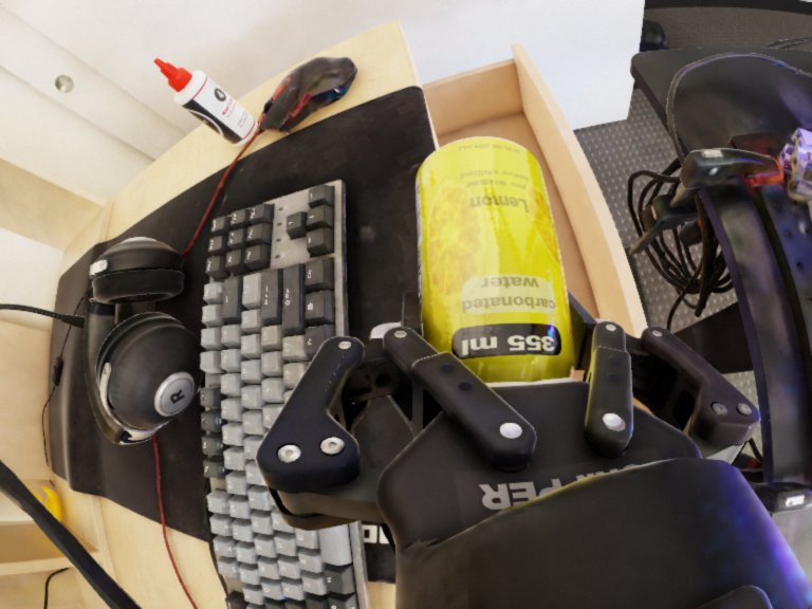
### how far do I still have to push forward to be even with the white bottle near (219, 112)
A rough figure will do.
approximately 8 inches

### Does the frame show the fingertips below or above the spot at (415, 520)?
above

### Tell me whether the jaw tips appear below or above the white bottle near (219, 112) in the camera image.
below

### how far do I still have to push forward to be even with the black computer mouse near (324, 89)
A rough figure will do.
approximately 8 inches

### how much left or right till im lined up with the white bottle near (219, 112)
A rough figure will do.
left: 9 inches

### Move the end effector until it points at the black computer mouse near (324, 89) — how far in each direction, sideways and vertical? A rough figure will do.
left: 5 inches, then up: 5 inches

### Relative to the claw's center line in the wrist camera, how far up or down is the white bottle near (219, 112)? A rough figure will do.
up: 5 inches

